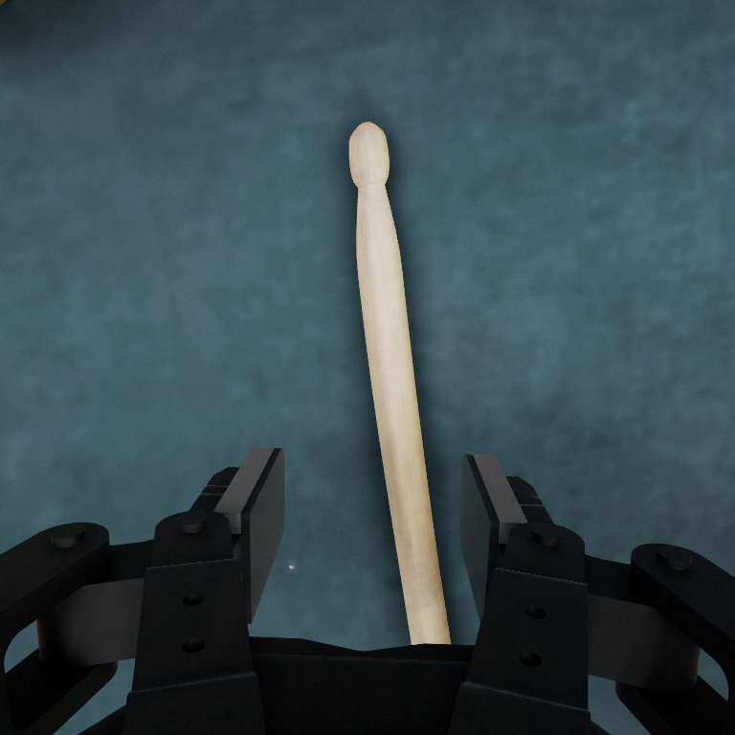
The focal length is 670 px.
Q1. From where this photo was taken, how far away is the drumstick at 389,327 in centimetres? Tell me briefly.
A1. Around 22.4cm.

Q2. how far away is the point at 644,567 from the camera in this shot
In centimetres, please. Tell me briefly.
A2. 10.1cm, roughly.

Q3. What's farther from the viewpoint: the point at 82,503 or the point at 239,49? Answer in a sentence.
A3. It's the point at 82,503.

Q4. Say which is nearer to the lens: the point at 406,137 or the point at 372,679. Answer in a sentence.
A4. I'd say the point at 372,679.

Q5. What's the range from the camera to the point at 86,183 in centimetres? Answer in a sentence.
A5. Its depth is about 23.1cm.

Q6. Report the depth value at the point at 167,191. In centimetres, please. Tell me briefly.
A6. 23.1cm or so.

